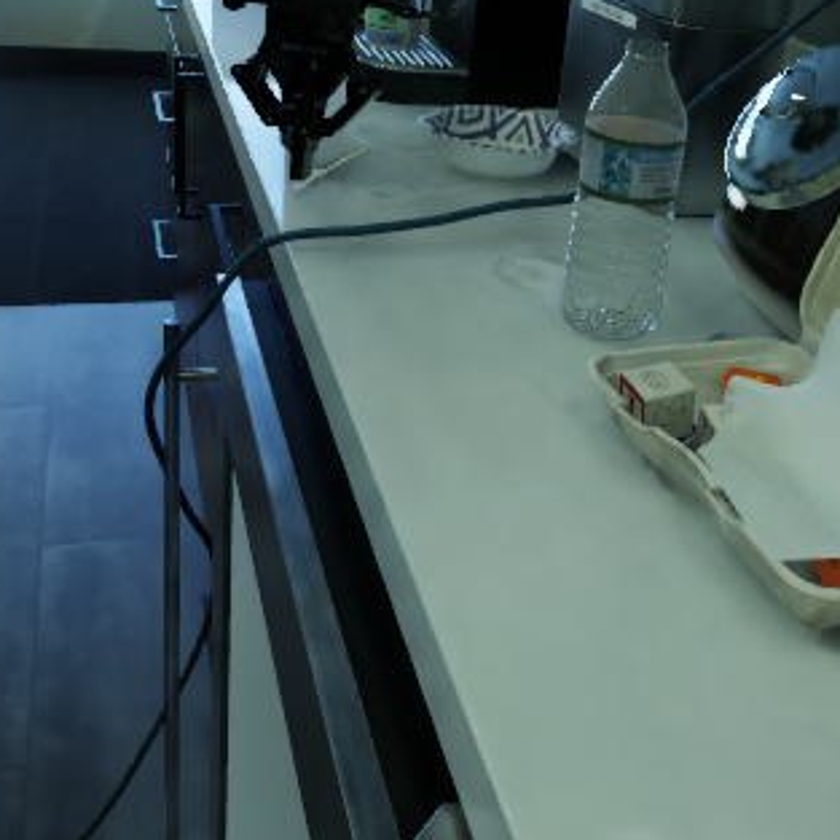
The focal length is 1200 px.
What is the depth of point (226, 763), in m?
1.041
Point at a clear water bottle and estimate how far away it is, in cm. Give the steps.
Position in the image: (637, 175)
Opposite edges: (605, 340), (649, 37)
Size in pixels = sqrt((649 - 605)^2 + (340 - 37)^2) = 306 px
Actual size: about 19.6 cm
Distance from the camera = focal length * actual size / size in pixels = 1200 * 19.6 / 306 = 76.9 cm
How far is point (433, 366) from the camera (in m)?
0.733
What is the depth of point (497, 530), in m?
0.579
